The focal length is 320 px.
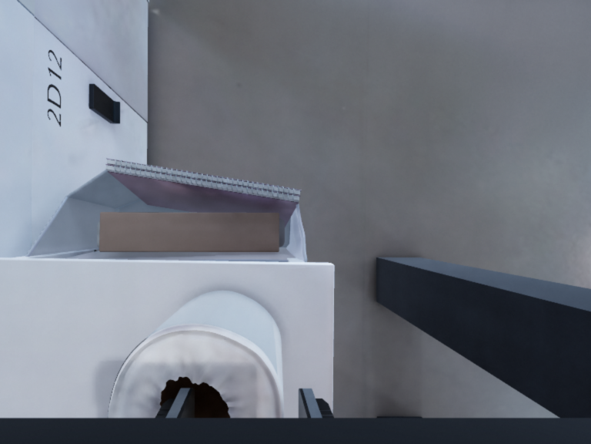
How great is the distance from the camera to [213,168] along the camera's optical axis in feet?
3.34

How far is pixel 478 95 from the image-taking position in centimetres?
112.0

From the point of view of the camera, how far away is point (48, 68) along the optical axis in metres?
0.50

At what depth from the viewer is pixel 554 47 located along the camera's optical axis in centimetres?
115.1

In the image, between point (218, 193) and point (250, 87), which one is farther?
point (250, 87)

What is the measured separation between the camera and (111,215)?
0.46 m

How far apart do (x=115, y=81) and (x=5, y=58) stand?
36.3 cm

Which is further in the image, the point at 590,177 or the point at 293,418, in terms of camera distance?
the point at 590,177

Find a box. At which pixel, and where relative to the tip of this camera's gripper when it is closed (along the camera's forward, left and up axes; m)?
(247, 237), offset (0.318, 0.049, 0.076)

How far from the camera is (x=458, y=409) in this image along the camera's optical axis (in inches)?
43.04

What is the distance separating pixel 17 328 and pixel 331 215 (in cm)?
88.4

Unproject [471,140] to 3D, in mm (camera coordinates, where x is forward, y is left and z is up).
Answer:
(1114, -552, 260)

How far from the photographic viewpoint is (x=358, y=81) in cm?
107.6

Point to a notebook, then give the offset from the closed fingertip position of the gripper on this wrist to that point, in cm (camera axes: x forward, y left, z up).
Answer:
(207, 199), offset (37.3, 12.7, 13.8)

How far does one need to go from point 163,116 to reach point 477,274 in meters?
0.95

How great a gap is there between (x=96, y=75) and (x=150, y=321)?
64.5 centimetres

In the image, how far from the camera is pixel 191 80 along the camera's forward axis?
3.325 ft

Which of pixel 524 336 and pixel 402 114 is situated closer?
pixel 524 336

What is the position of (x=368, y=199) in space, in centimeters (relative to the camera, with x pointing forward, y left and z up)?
(107.3, -22.3, 7.3)
